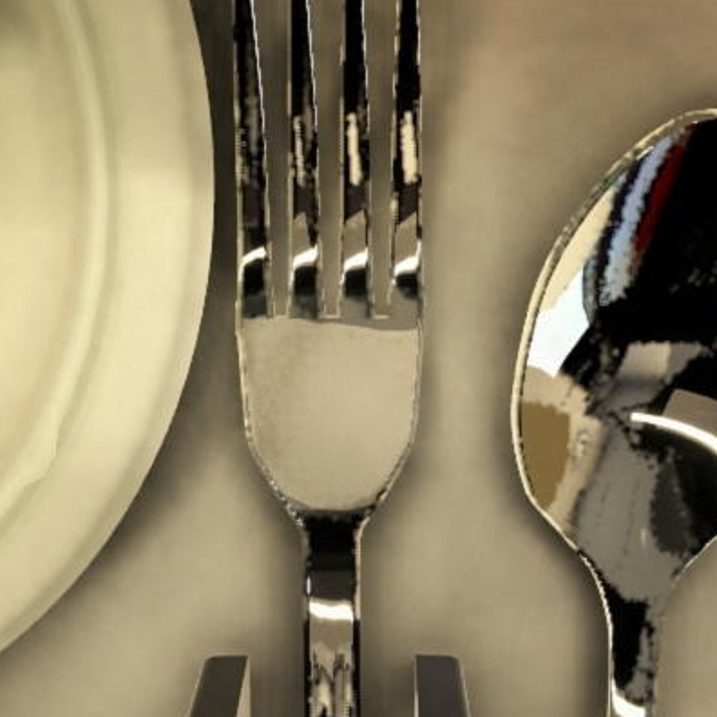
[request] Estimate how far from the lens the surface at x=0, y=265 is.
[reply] 14.1 centimeters
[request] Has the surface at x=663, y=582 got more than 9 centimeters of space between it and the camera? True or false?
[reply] True
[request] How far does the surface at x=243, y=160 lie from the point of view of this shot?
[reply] 13.5 centimeters
